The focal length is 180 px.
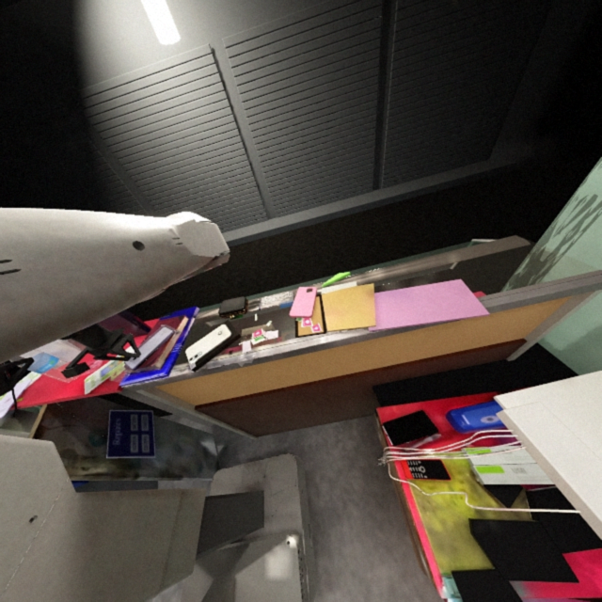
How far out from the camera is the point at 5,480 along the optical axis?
0.238m

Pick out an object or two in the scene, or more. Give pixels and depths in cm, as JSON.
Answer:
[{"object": "tan card", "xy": [353, 300], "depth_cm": 60.3}, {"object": "lilac sheet", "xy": [433, 298], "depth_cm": 54.2}, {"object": "black flat box", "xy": [216, 350], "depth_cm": 57.0}, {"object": "pink phone case", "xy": [297, 309], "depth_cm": 62.3}, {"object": "black rectangular slab", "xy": [436, 470], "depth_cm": 58.0}, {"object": "clear floral phone case", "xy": [275, 298], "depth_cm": 70.2}]

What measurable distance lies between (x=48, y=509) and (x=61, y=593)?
0.116m

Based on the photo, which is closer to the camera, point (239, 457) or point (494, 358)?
point (494, 358)

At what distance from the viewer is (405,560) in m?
0.840

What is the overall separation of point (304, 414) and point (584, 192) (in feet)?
4.726

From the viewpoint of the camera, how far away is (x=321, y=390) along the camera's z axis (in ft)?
2.656

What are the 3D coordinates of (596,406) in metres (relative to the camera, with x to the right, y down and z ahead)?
(0.804, 0.287, 0.482)

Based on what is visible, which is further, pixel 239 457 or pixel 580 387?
pixel 239 457

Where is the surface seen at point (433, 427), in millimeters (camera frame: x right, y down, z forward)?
(491, 470, 659)

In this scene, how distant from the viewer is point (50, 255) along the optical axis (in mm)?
137

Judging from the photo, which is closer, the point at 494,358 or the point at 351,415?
the point at 494,358

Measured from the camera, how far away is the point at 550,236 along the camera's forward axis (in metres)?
0.689

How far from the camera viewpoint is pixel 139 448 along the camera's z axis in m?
0.814

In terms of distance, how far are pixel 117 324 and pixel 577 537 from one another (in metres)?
1.494

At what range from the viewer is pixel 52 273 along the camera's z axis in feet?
0.448

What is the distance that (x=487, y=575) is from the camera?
0.441 m

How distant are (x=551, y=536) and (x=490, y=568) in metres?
0.174
